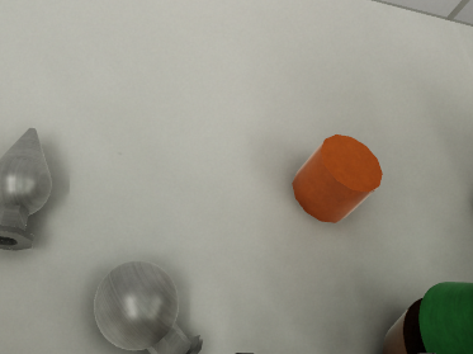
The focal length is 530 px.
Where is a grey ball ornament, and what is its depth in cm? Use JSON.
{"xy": [137, 311], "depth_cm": 23.2}
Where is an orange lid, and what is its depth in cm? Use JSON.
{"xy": [330, 185], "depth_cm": 32.3}
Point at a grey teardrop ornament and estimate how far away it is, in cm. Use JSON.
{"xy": [25, 193], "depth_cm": 26.1}
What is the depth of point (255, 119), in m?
0.39
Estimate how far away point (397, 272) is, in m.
0.34
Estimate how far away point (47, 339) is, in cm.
24.9
